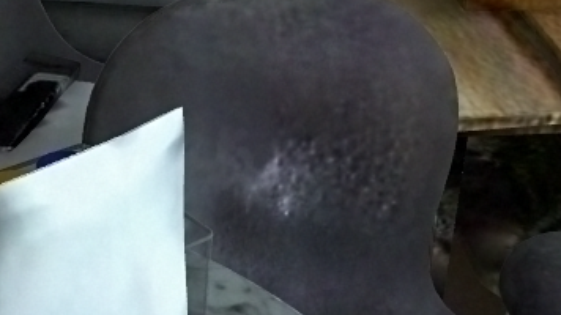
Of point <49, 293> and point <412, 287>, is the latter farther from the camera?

Yes.

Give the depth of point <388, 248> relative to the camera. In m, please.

1.57 metres.

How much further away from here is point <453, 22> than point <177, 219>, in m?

1.44 metres.

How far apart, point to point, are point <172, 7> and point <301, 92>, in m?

0.17 metres.

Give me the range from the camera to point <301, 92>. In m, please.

1.48 metres.

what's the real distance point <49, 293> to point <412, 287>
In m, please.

0.83 metres.

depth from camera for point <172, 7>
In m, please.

1.40 metres.

